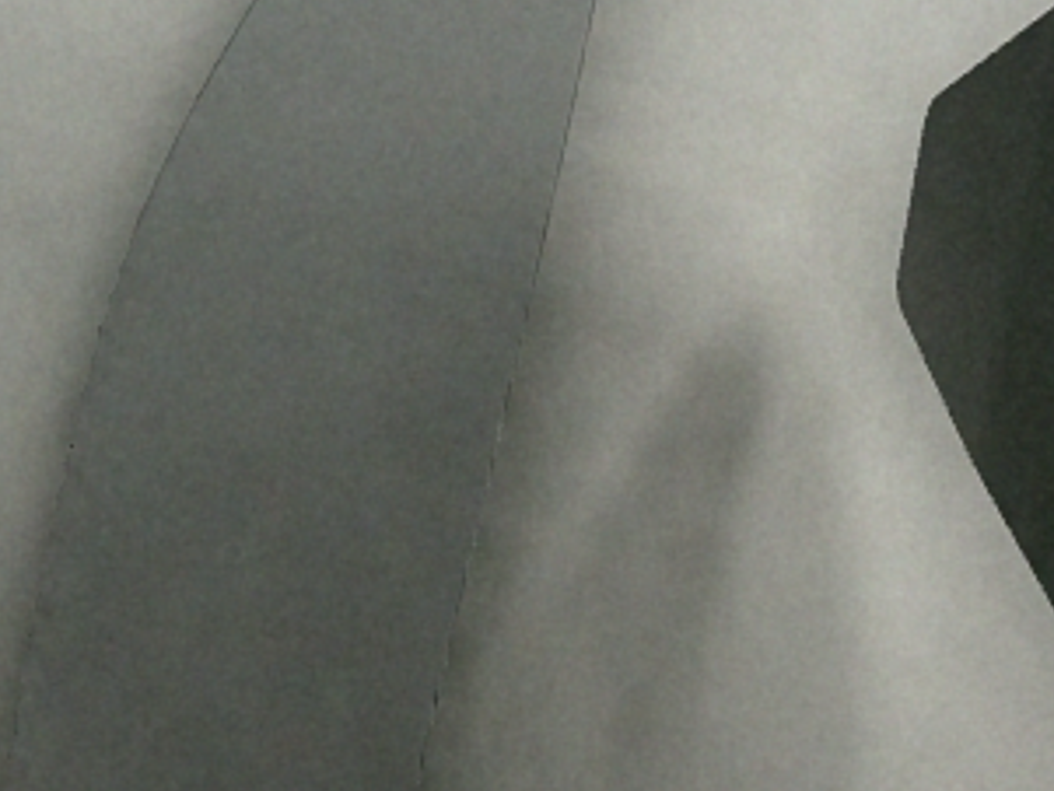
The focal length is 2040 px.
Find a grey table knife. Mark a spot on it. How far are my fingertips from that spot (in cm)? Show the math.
Where the fingertips would meet: at (299, 190), depth ≈ 10.1 cm
Grey table knife: at (418, 141), depth ≈ 11.6 cm
Forward = object depth − fingertip depth = 11.6 − 10.1 = 1.5 cm
Right of the fingertips ≈ 0.7 cm
Down from the fingertips ≈ -0.2 cm
Total distance = √(forward² + right² + down²) = √(1.5² + 0.7² + (-0.2)²) = 1.7 cm
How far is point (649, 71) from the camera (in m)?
0.122
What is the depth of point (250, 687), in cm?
10.5
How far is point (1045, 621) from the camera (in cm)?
11.0
